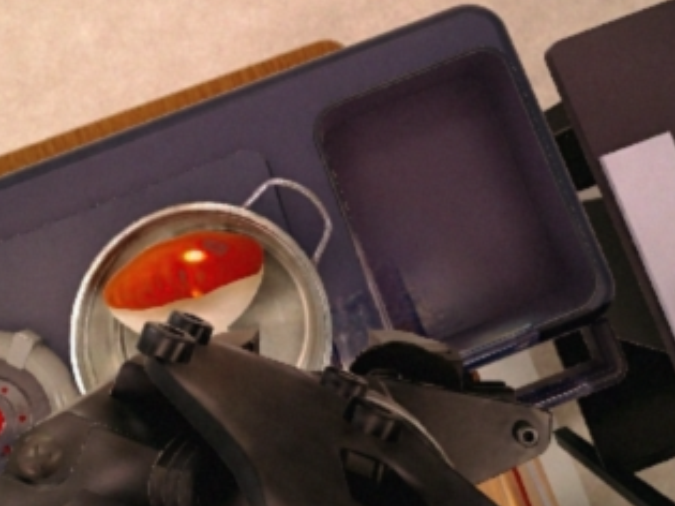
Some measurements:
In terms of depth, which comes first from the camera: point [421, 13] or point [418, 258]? point [418, 258]
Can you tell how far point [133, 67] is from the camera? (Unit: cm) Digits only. 97.8
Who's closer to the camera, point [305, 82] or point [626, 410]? point [305, 82]
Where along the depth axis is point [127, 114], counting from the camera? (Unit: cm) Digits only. 30.9
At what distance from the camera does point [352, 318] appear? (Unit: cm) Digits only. 27.1
